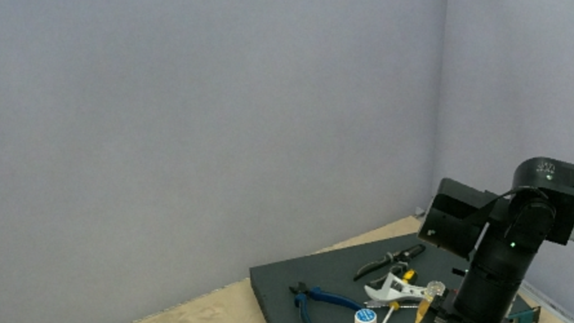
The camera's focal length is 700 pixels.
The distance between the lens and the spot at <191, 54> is 1.16 meters.
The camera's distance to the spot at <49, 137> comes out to 1.09 meters.
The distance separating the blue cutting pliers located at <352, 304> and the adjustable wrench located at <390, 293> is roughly 0.07 meters.
